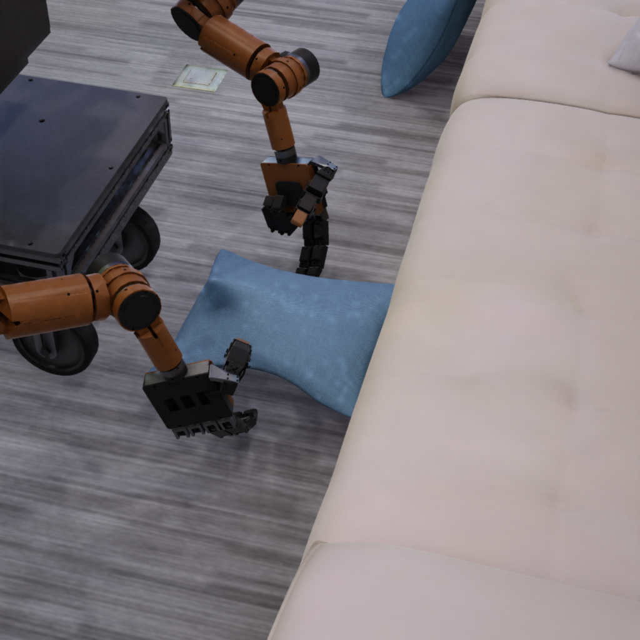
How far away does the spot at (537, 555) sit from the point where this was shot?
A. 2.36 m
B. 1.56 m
B

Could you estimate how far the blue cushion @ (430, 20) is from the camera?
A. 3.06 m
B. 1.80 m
A

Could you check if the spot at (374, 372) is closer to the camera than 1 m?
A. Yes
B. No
B

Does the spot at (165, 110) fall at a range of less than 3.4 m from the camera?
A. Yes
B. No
A

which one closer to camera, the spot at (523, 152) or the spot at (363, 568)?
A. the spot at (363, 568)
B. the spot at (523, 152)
A

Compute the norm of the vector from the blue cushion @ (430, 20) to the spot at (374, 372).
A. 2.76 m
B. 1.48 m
B

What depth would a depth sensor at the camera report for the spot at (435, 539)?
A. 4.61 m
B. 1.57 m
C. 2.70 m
B

